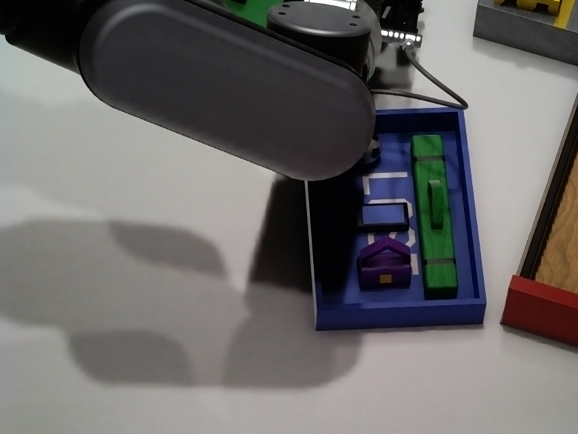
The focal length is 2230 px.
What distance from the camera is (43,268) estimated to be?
1394mm

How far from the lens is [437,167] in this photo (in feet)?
4.634

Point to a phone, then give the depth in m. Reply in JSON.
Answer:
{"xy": [377, 219], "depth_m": 1.403}

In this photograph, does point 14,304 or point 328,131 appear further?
point 14,304

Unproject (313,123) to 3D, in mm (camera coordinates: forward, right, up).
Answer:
(1180, 13, 49)

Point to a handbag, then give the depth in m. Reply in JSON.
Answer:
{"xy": [379, 270], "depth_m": 1.373}

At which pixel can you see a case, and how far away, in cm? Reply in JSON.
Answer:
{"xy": [436, 243], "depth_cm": 138.3}

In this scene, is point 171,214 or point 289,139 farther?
point 171,214

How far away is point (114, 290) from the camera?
1.387m

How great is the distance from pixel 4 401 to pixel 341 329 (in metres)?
0.211

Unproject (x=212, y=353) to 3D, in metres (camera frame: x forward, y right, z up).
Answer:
(1.365, -0.047, -0.084)

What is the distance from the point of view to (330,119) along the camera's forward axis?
1181mm

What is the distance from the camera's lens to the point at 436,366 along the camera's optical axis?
53.66 inches

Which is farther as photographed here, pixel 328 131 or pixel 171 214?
pixel 171 214

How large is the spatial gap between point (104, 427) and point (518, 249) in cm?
28.6

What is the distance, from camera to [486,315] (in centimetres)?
138.2

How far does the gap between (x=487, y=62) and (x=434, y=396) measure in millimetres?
253

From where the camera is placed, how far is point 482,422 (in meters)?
1.343

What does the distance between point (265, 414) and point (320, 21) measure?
26.1 cm

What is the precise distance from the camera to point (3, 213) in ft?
4.644
